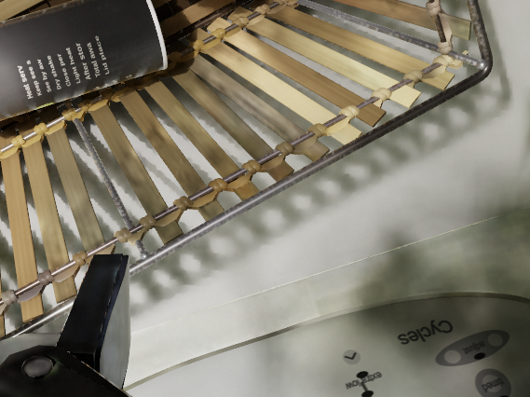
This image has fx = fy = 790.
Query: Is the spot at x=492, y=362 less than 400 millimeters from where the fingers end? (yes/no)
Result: Yes.
